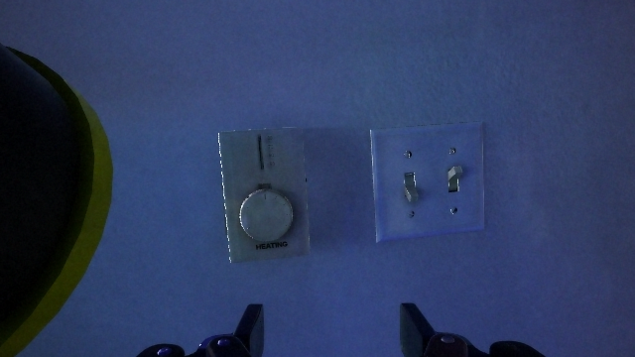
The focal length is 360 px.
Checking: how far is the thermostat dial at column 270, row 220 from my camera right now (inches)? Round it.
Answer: 12 inches.
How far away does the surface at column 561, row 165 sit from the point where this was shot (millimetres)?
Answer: 383 millimetres.
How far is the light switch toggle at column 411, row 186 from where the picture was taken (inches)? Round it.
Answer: 14 inches.
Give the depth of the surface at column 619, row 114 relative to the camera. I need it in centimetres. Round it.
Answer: 39 centimetres.
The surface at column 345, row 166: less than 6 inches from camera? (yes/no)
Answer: No.
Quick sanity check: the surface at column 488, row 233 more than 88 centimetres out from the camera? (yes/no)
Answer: No.
